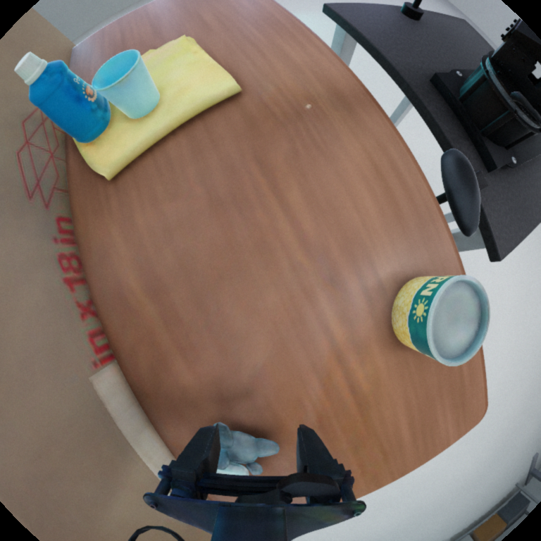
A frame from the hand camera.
The approach-axis offset between the TCP and the blue detergent bottle near (79, 119) is 1.0 centimeters.
The side-to-side move that centers the gripper on the point at (162, 151) is 9.3 centimeters to the left.
Relative to the end effector, the blue detergent bottle near (79, 119) falls on the left.
To touch the yellow cloth near (187, 63), the robot must shift its gripper 8.3 centimeters to the left, 33.7 centimeters up and 4.8 centimeters forward.
Depth-wise, along the approach, the point at (470, 417) lies in front of the fingers by 5.8 centimeters.
Right now, the point at (87, 313) is 18.2 centimeters from the gripper tips.
The TCP must translate sideways to align with the point at (470, 417), by 24.4 centimeters to the right.
